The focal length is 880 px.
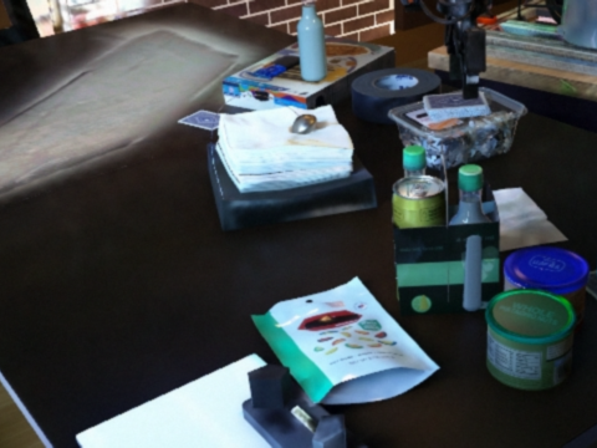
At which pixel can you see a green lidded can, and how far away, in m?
(524, 368), 0.849 m

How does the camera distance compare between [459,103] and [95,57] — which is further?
[95,57]

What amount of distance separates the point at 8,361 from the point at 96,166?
528 millimetres

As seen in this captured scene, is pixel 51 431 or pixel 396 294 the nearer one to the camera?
pixel 51 431

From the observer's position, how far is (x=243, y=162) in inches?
47.06

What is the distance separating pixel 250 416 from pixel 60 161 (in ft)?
2.593

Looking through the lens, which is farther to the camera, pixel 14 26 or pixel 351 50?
pixel 14 26

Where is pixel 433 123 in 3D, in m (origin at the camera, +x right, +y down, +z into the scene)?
(0.200, -0.148, 1.305)

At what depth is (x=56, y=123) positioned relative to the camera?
1637mm

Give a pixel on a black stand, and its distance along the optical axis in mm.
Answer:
(286, 202), 1203 mm

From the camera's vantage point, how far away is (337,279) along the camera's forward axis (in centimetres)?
107.1

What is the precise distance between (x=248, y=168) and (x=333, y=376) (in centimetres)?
42.9

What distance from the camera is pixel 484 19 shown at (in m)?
1.663

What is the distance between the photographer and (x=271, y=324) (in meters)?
0.980

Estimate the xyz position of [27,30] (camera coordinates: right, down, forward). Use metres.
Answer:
(-0.735, -0.525, 2.395)

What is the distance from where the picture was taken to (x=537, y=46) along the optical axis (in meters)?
1.541

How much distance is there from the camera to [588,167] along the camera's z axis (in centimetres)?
128.5

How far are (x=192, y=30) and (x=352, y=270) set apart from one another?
3.985ft

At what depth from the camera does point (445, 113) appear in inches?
51.72

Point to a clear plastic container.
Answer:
(459, 144)
